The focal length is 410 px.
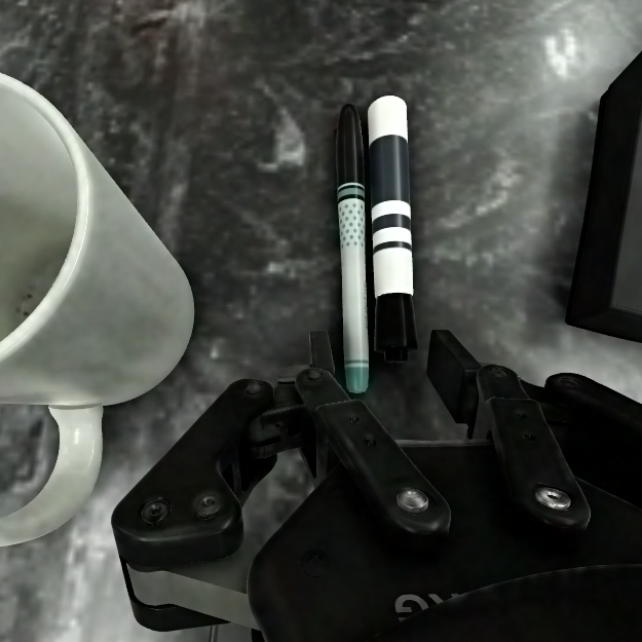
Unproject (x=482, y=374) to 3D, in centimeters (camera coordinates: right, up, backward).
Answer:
(4.8, -1.6, -12.6)

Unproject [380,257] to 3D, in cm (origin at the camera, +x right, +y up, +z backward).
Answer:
(2.5, 2.7, -17.9)

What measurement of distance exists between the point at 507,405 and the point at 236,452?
2.67 inches

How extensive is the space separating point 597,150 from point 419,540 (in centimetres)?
21.8

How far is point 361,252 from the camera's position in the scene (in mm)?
184

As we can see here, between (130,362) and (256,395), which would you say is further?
(130,362)

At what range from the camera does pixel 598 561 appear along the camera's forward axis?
6.9cm

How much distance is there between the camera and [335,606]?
6.0cm

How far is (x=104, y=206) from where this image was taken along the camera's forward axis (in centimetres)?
9.8

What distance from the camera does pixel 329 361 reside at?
139 mm

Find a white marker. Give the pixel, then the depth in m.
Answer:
(353, 350), 0.174 m

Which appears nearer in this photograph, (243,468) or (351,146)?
(243,468)

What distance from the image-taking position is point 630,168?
178mm

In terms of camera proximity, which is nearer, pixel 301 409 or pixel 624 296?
pixel 301 409

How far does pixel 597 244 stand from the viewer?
0.184 metres

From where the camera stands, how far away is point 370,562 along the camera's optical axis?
6.8cm

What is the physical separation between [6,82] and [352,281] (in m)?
0.128

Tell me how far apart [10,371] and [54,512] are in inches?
2.51
